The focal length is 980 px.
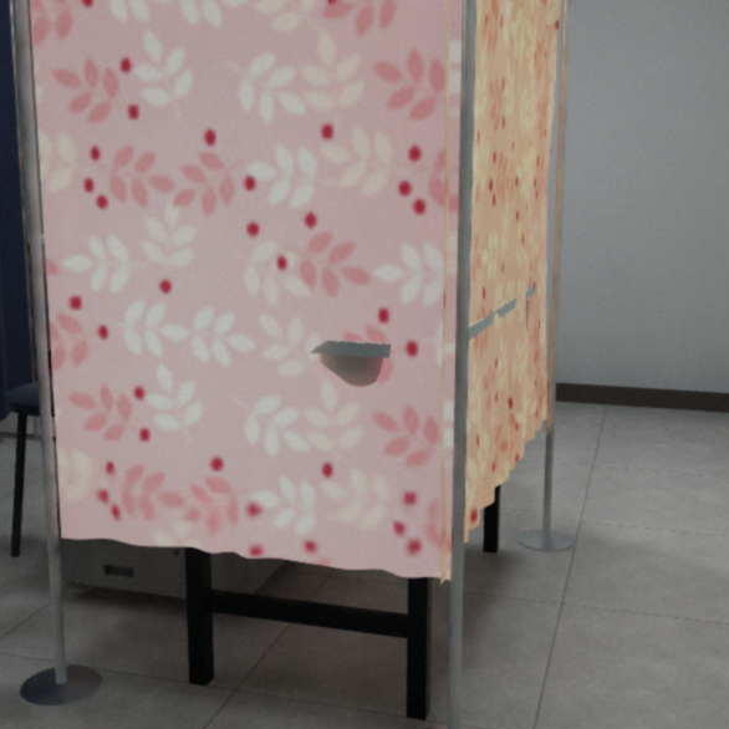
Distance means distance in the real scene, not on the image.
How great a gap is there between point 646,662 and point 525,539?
71.1 centimetres

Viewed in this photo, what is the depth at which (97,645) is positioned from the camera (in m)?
2.196

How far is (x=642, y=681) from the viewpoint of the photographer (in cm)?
203.9

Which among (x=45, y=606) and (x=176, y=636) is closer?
(x=176, y=636)

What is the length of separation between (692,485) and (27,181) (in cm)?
240.4

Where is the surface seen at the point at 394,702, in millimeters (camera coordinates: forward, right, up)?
(1959, 61, -672)

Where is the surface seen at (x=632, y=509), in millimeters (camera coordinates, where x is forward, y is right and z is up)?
(3075, 841, -454)

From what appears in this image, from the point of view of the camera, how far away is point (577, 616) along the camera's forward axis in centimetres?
233.5

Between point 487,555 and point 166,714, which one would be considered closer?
point 166,714

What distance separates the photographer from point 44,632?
2.254 m

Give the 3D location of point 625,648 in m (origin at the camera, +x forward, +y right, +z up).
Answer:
(2.177, 0.578, -0.630)

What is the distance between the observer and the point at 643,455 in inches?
143.90

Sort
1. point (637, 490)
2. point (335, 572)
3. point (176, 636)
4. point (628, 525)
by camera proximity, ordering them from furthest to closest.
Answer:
point (637, 490) > point (628, 525) > point (335, 572) > point (176, 636)

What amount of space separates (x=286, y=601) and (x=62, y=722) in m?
0.478

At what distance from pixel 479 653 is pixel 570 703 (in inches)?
10.18

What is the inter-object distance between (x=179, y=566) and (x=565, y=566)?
102.5cm

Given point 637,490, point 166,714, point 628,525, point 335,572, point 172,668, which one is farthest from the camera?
point 637,490

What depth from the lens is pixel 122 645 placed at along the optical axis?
7.203 feet

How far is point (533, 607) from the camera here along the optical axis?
2.382 m

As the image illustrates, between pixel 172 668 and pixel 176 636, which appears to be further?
pixel 176 636

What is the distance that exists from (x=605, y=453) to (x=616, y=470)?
0.219 metres

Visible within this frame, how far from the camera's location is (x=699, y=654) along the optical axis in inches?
84.60

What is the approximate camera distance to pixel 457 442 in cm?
166.7
